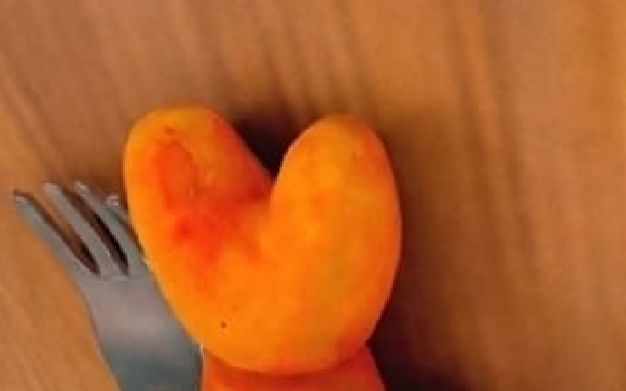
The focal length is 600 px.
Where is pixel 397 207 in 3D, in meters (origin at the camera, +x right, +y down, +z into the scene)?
(0.009, 0.001, 0.063)

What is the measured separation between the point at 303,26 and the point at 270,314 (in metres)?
0.03

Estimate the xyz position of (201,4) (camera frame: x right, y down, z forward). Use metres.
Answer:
(-0.014, -0.024, 0.076)

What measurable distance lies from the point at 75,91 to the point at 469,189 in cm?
6.1

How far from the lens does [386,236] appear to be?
2.40 inches

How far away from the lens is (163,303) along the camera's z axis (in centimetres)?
10.0

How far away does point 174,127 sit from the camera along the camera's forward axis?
0.07 meters

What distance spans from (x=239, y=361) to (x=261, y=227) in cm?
1.7

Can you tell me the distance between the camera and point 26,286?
0.12m

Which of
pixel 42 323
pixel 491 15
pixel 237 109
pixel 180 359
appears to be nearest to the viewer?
pixel 491 15

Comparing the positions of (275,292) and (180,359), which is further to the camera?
(180,359)

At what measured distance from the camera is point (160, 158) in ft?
0.22

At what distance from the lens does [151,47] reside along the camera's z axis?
0.270 ft

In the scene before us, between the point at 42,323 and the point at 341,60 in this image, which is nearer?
the point at 341,60

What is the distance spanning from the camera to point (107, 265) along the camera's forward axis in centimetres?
10.3

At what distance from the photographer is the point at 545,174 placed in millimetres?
64
